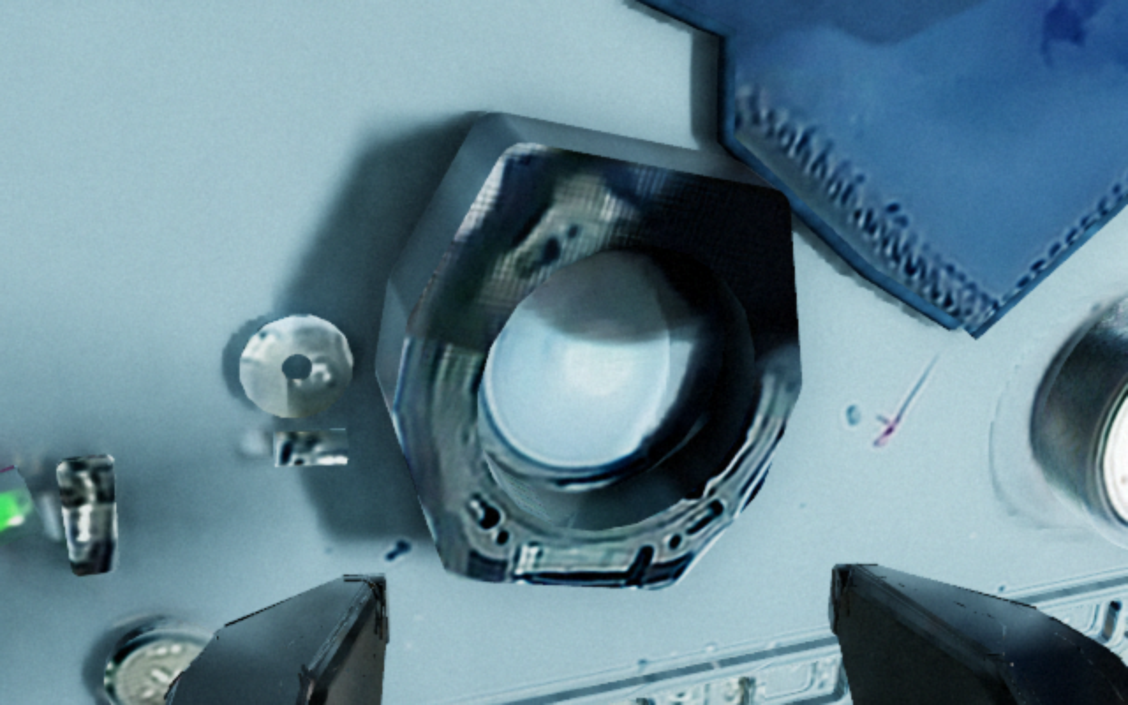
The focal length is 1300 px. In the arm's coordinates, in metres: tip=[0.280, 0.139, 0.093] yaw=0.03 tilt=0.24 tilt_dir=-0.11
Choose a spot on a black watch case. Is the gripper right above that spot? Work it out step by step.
Black watch case: at (552, 319)
Going straight down, the gripper lands at: (510, 406)
Gap right in the picture ≈ 0.004 m
Gap up in the picture ≈ 0.009 m
Picture right, in the arm's axes = (cos(yaw), sin(yaw)) = (cos(0.03), sin(0.03)) = (1.000, 0.030)
Picture up, in the arm's axes = (-sin(yaw), cos(yaw)) = (-0.030, 1.000)
Move = gap right × picture right + gap up × picture up = 0.004 × (1.000, 0.030) + 0.009 × (-0.030, 1.000) = (0.004, 0.009) m
New position = tip + move = (0.280, 0.139) + (0.004, 0.009) = (0.284, 0.148) m
Length of the move = √(0.004² + 0.009²) = 0.010 m
Lined up (within 0.02 m)? 0.010 < 0.02, so yes
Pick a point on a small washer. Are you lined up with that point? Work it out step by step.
Small washer: at (300, 402)
Going straight down, the gripper lands at: (510, 406)
Gap right in the picture ≈ -0.021 m
Gap up in the picture ≈ 0.002 m
Picture right, in the arm's axes = (cos(yaw), sin(yaw)) = (cos(0.03), sin(0.03)) = (1.000, 0.030)
Picture up, in the arm's axes = (-sin(yaw), cos(yaw)) = (-0.030, 1.000)
Move = gap right × picture right + gap up × picture up = -0.021 × (1.000, 0.030) + 0.002 × (-0.030, 1.000) = (-0.021, 0.001) m
New position = tip + move = (0.280, 0.139) + (-0.021, 0.001) = (0.259, 0.140) m
Length of the move = √((-0.021)² + 0.001²) = 0.021 m
Lined up (within 0.02 m)? 0.021 ≥ 0.02, so no
